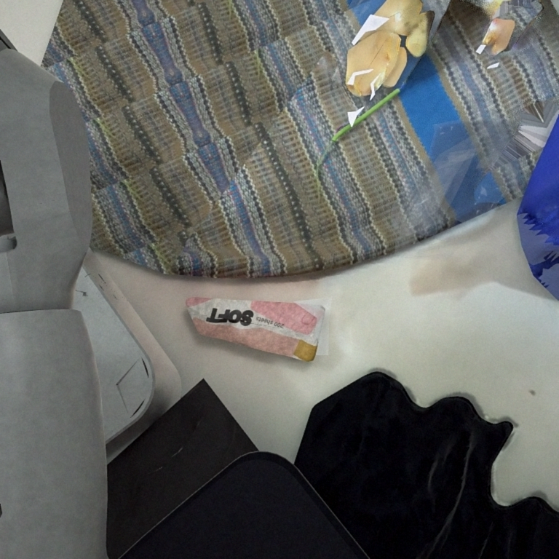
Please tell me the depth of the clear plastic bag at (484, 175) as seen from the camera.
39.6 in
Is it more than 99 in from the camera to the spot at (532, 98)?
no
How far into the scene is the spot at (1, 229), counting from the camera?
18.4 in
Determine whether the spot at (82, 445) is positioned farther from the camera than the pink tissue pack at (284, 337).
no
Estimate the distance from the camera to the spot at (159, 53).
42.1 in
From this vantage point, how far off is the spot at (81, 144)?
19.3 in
